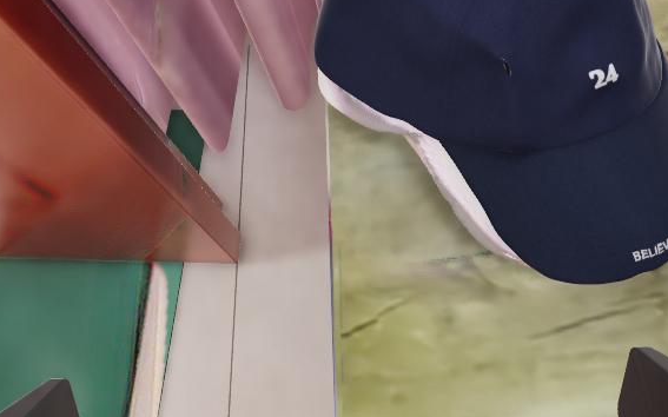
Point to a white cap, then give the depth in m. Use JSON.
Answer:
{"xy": [437, 169], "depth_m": 0.410}

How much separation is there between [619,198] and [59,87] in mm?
417

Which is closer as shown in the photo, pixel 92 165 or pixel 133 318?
pixel 92 165

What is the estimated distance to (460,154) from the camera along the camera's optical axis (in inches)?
15.60

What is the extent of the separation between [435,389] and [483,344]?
0.04 meters

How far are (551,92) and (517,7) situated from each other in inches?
1.91

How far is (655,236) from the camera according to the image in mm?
377

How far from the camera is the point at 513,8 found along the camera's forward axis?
0.35 m

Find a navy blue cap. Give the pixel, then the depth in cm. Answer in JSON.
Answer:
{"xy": [518, 28], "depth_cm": 34.9}

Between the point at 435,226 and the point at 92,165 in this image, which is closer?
the point at 435,226

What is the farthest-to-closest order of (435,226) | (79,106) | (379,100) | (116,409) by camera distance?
(116,409)
(79,106)
(435,226)
(379,100)

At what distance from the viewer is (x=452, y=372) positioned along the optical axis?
424 millimetres

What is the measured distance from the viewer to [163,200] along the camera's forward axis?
77.3 cm

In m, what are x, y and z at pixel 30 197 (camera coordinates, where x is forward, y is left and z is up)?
(0.796, 0.345, 0.013)

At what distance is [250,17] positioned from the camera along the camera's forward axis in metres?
0.81

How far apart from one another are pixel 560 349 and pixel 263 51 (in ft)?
1.91

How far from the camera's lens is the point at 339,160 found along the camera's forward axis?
487 mm

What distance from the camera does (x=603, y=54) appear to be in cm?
36.2

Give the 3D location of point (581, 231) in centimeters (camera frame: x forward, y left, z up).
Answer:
(38.0, -13.4, -1.2)
